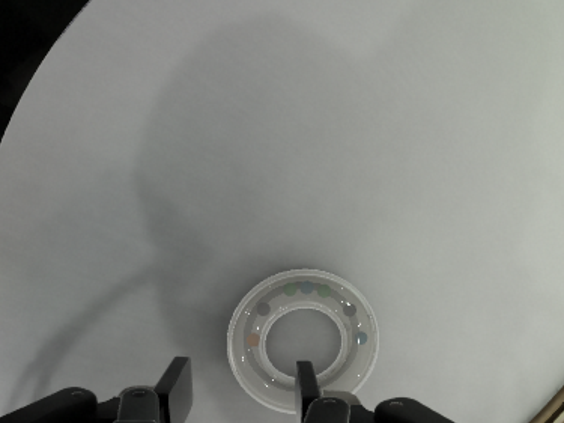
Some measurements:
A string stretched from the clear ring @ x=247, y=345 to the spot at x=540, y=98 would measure 0.261 meters.
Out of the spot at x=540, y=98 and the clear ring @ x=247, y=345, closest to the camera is the clear ring @ x=247, y=345.
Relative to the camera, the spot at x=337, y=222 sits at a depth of 0.211 meters.
